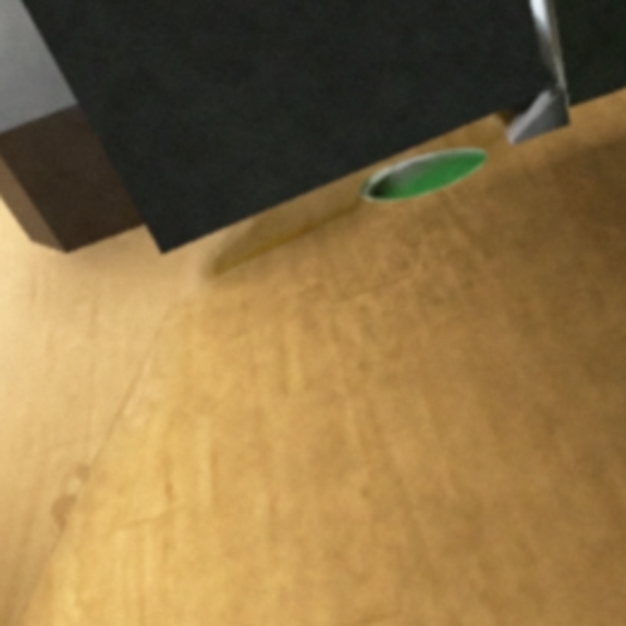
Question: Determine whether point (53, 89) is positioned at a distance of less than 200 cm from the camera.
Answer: yes

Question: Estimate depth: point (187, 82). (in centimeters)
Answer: ~95.7 cm

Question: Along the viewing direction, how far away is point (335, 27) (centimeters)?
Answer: ~96.0 cm

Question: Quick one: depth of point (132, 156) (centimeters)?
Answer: ~99.8 cm

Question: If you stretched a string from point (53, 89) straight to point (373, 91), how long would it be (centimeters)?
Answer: ~43.0 cm

